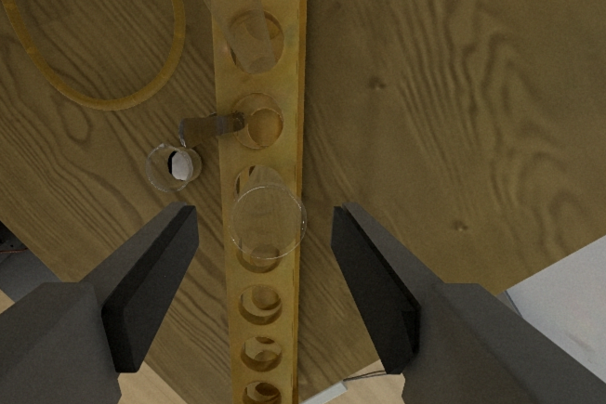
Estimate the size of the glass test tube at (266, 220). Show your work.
Real size: about 2.1 cm
Edges: (245, 253), (288, 187)
Apparent size = sqrt((288 - 245)^2 + (253 - 187)^2) = 79 px
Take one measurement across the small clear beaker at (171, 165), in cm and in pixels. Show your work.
Real size: about 3.7 cm
Edges: (157, 146), (186, 184)
Apparent size = sqrt((186 - 157)^2 + (184 - 146)^2) = 48 px
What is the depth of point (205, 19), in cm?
25.4
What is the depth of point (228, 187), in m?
0.162
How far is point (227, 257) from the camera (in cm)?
17.4
